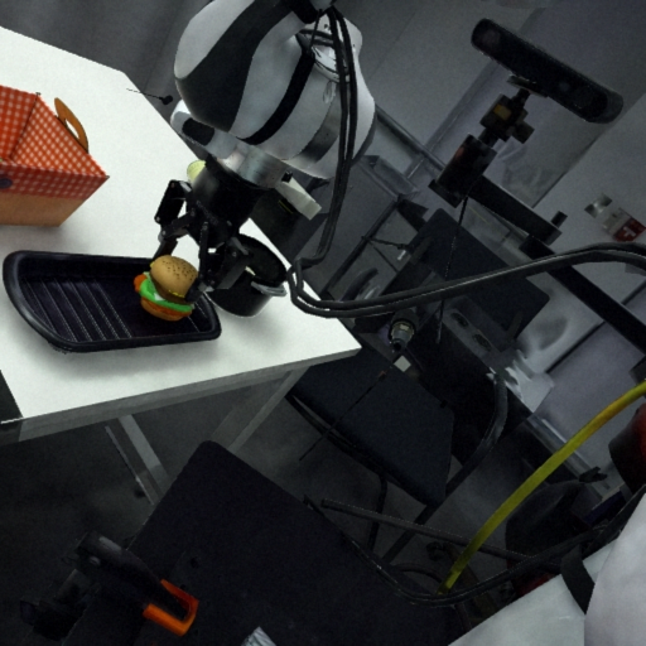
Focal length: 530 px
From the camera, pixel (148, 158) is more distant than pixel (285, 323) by 15 cm.
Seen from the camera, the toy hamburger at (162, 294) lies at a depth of 64 cm.
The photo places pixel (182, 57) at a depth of 41 cm.
